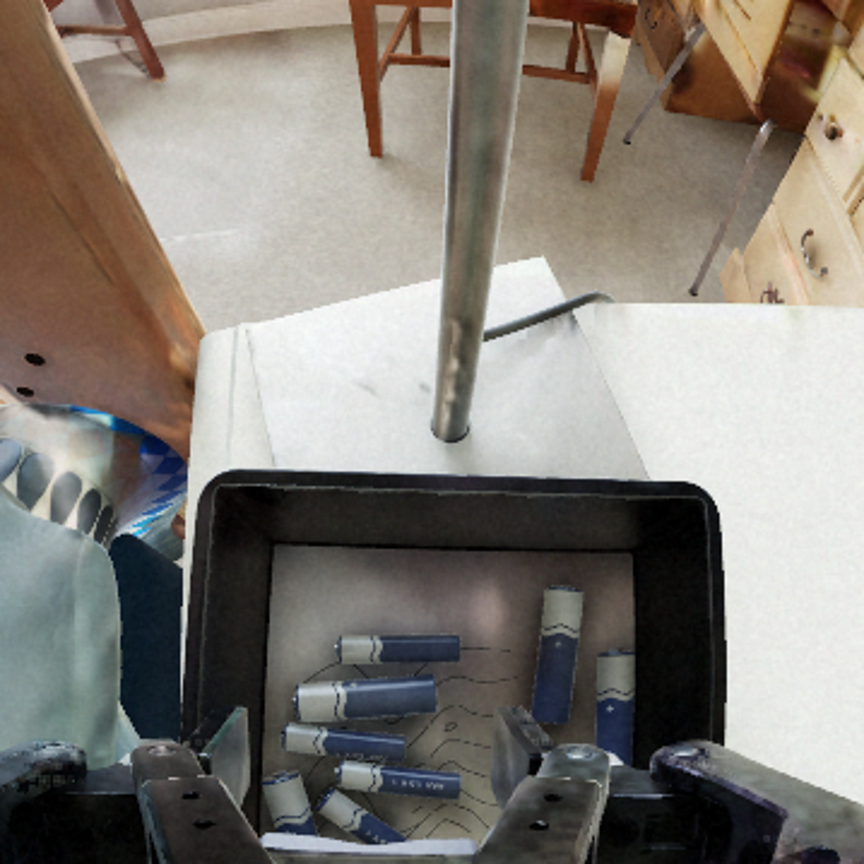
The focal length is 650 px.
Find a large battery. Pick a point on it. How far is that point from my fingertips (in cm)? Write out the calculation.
Where the fingertips would meet: at (371, 743), depth ≈ 15.0 cm
Large battery: at (306, 696), depth ≈ 21.1 cm
Ahead = object depth - fingertip depth = 21.1 - 15.0 = 6.1 cm
Right of the fingertips ≈ -2.2 cm
Down from the fingertips ≈ 1.1 cm
Straight-line distance = sqrt(ahead^2 + right^2 + down^2) = sqrt(6.1^2 + (-2.2)^2 + 1.1^2) = 6.6 cm
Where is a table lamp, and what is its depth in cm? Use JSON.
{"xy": [564, 417], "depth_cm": 26.7}
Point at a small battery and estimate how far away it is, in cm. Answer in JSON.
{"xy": [403, 778], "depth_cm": 20.6}
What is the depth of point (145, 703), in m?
0.433
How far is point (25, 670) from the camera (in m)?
0.186
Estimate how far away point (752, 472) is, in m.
0.268
